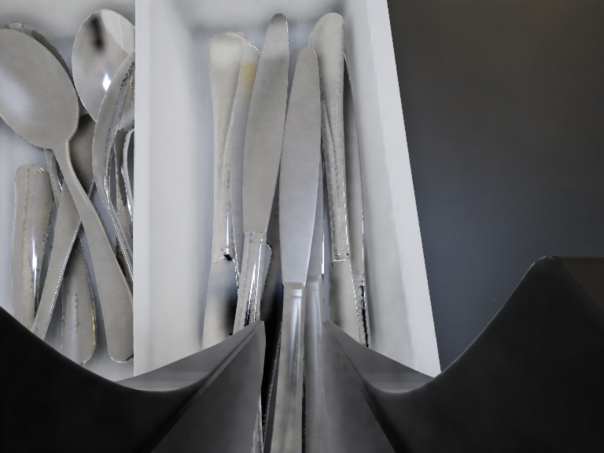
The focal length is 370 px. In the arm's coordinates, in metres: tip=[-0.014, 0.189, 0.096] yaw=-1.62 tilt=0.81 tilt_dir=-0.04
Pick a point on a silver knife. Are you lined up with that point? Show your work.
Silver knife: at (299, 202)
Where the gripper would land, going straight down: (295, 323)
Offset right in the picture ~ 0.001 m
Offset up in the picture ~ 0.052 m
Picture right, in the arm's axes = (cos(yaw), sin(yaw)) = (cos(-1.62), sin(-1.62)) = (-0.049, -0.999)
Picture up, in the arm's axes = (-sin(yaw), cos(yaw)) = (0.999, -0.049)
Move = offset right * picture right + offset up * picture up = 0.001 * (-0.049, -0.999) + 0.052 * (0.999, -0.049) = (0.052, -0.004) m
Target = tip + move = (-0.014, 0.189) + (0.052, -0.004) = (0.038, 0.185) m
Length of the move = sqrt(0.052**2 + (-0.004)**2) = 0.052 m
Lined up (within 0.02 m)? 0.052 >= 0.02, so no
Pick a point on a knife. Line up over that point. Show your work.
Knife: at (262, 120)
Where the gripper would land, going straight down: (295, 323)
Offset right in the picture ~ -0.016 m
Offset up in the picture ~ 0.091 m
Picture right, in the arm's axes = (cos(yaw), sin(yaw)) = (cos(-1.62), sin(-1.62)) = (-0.049, -0.999)
Picture up, in the arm's axes = (-sin(yaw), cos(yaw)) = (0.999, -0.049)
Move = offset right * picture right + offset up * picture up = -0.016 * (-0.049, -0.999) + 0.091 * (0.999, -0.049) = (0.092, 0.012) m
Target = tip + move = (-0.014, 0.189) + (0.092, 0.012) = (0.078, 0.201) m
Length of the move = sqrt(0.092**2 + 0.012**2) = 0.093 m
Lined up to begin with (within 0.02 m)? 0.093 >= 0.02, so no
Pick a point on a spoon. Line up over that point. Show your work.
Spoon: at (26, 104)
Where the gripper would land, going straight down: (295, 323)
Offset right in the picture ~ -0.127 m
Offset up in the picture ~ 0.100 m
Picture right, in the arm's axes = (cos(yaw), sin(yaw)) = (cos(-1.62), sin(-1.62)) = (-0.049, -0.999)
Picture up, in the arm's axes = (-sin(yaw), cos(yaw)) = (0.999, -0.049)
Move = offset right * picture right + offset up * picture up = -0.127 * (-0.049, -0.999) + 0.100 * (0.999, -0.049) = (0.106, 0.122) m
Target = tip + move = (-0.014, 0.189) + (0.106, 0.122) = (0.092, 0.311) m
Length of the move = sqrt(0.106**2 + 0.122**2) = 0.162 m
Lined up to begin with (within 0.02 m)? 0.162 >= 0.02, so no
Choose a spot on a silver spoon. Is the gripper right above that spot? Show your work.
Silver spoon: at (112, 112)
Where the gripper would land, going straight down: (295, 323)
Offset right in the picture ~ -0.069 m
Offset up in the picture ~ 0.081 m
Picture right, in the arm's axes = (cos(yaw), sin(yaw)) = (cos(-1.62), sin(-1.62)) = (-0.049, -0.999)
Picture up, in the arm's axes = (-sin(yaw), cos(yaw)) = (0.999, -0.049)
Move = offset right * picture right + offset up * picture up = -0.069 * (-0.049, -0.999) + 0.081 * (0.999, -0.049) = (0.084, 0.065) m
Target = tip + move = (-0.014, 0.189) + (0.084, 0.065) = (0.070, 0.254) m
Length of the move = sqrt(0.084**2 + 0.065**2) = 0.106 m
Lined up (within 0.02 m)? 0.106 >= 0.02, so no
